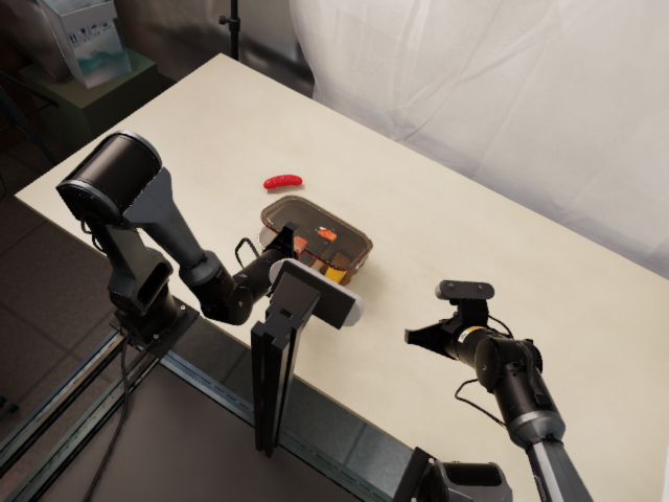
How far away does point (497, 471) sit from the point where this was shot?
63.0 centimetres.
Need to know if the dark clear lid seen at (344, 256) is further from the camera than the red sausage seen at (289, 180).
No.
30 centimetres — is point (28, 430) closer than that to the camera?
No.
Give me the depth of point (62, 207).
95.3 centimetres.
